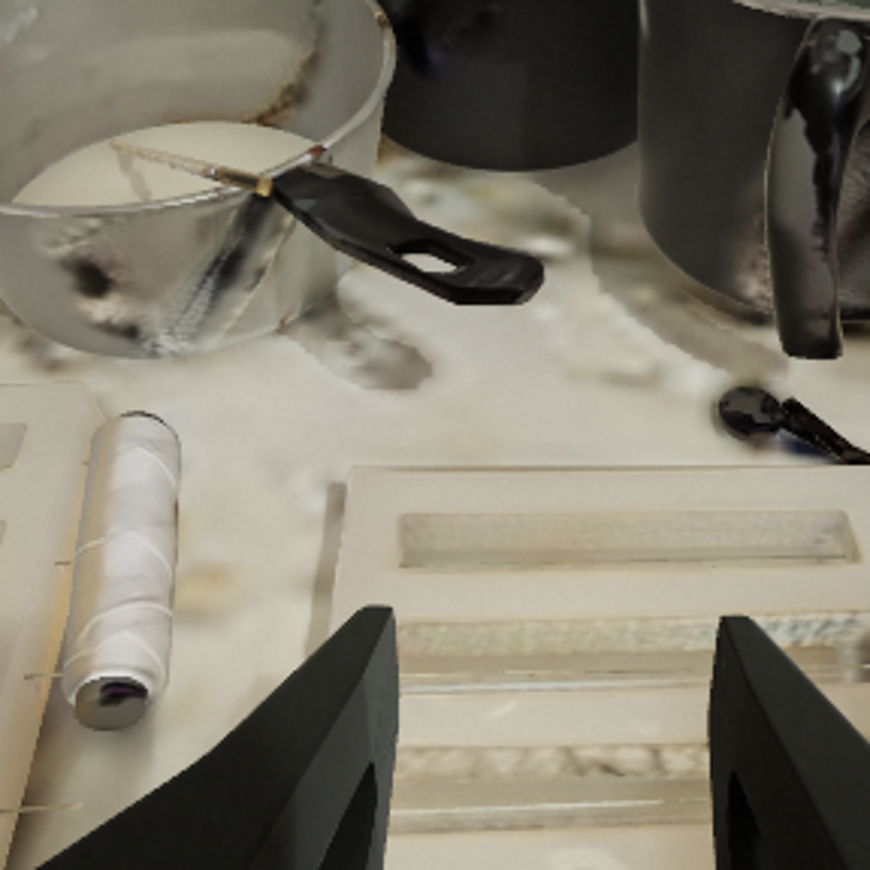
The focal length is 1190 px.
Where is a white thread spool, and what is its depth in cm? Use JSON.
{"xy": [128, 505], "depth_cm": 35.6}
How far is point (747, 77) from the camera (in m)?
0.38
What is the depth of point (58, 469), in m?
0.37
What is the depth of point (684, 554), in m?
0.37
